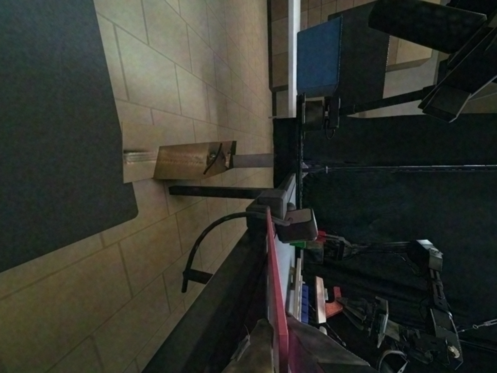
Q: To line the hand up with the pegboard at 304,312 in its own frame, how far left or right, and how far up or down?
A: Shift 109 mm right and 220 mm down.
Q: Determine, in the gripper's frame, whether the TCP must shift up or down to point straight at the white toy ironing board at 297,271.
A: Move down.
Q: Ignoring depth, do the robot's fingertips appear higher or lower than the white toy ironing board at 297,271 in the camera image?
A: In the camera image, the robot's fingertips appear lower than the white toy ironing board at 297,271.
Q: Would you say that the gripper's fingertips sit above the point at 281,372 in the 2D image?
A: Yes.
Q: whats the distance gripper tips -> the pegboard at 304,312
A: About 373 mm straight-line.
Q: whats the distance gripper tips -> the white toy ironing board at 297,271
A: About 401 mm straight-line.
